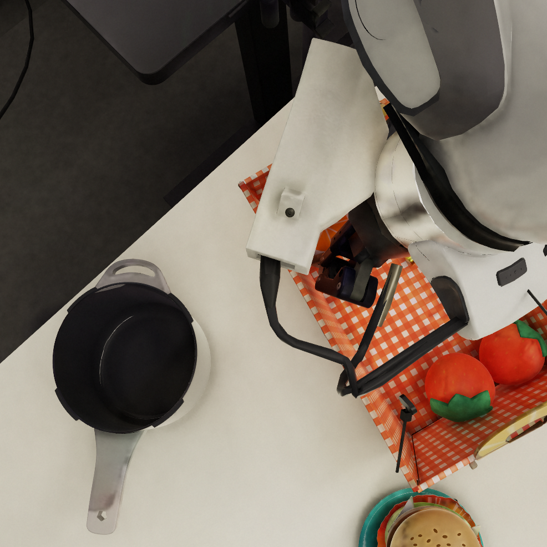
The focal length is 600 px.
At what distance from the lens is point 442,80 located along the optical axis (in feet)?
0.75

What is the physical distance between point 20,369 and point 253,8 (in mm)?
680

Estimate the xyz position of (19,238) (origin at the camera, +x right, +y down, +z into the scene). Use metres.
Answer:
(-0.608, -0.084, 1.421)

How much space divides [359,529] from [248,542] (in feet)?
0.30

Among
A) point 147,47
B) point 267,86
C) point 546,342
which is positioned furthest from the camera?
point 267,86

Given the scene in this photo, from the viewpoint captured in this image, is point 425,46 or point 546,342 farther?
point 546,342

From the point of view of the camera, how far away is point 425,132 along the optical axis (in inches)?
10.40

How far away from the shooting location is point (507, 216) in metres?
0.25

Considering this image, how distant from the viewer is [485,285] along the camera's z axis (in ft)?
1.07

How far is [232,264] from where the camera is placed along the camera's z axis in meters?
0.56

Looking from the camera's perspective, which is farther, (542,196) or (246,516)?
(246,516)

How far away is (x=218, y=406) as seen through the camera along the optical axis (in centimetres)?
52.6

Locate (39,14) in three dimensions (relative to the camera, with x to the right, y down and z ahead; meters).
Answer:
(-0.617, -0.684, 1.569)

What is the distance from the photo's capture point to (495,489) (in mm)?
494

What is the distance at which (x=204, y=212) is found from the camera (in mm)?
570

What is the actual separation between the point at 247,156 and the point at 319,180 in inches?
10.34

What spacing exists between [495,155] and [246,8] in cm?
43.2

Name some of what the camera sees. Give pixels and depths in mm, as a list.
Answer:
- black pot (101, 357): 538 mm
- round red-orange toy (452, 393): 456 mm
